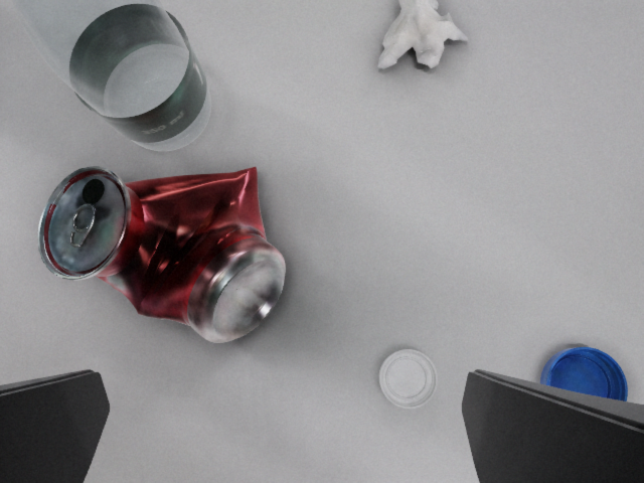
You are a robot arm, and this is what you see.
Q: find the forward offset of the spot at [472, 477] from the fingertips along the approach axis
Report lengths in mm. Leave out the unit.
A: 101
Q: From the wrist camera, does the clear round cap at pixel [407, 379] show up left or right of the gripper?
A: right
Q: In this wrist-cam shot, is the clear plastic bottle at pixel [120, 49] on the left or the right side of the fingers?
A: left
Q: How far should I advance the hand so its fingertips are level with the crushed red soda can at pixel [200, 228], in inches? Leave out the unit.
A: 7.0
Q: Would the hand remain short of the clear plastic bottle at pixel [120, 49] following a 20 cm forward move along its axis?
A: no
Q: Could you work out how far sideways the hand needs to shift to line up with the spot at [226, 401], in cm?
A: 4.4 to the left
